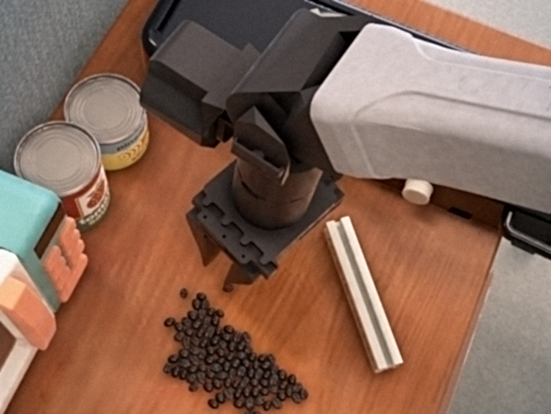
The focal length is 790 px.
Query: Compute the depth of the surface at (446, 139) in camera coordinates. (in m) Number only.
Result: 0.351
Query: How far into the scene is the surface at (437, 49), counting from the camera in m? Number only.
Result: 0.374
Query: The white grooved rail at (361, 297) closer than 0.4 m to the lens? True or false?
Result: False.
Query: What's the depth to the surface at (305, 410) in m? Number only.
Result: 0.645
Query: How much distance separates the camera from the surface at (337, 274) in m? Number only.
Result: 0.692
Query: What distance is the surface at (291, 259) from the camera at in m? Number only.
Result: 0.694
